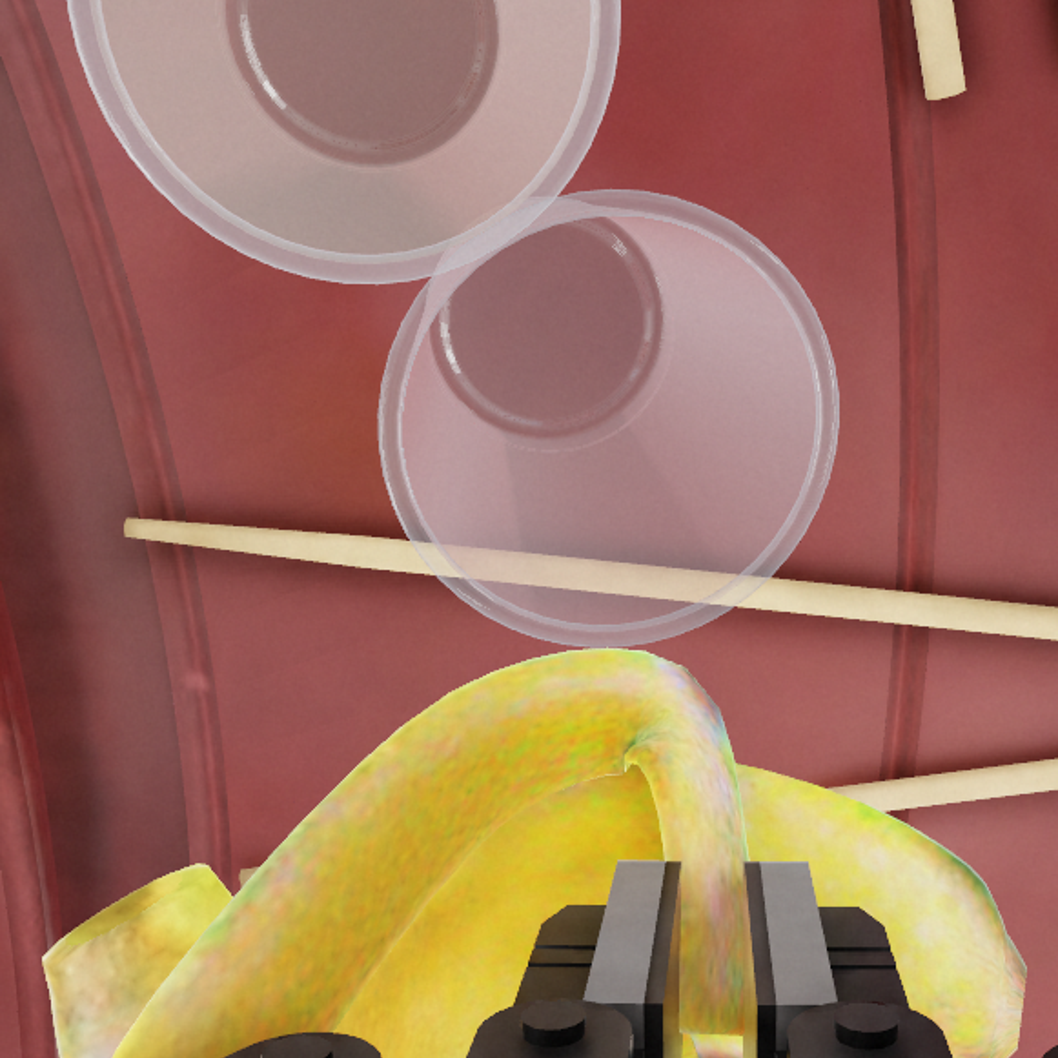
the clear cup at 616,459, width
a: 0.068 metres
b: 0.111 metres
a: 0.068 metres
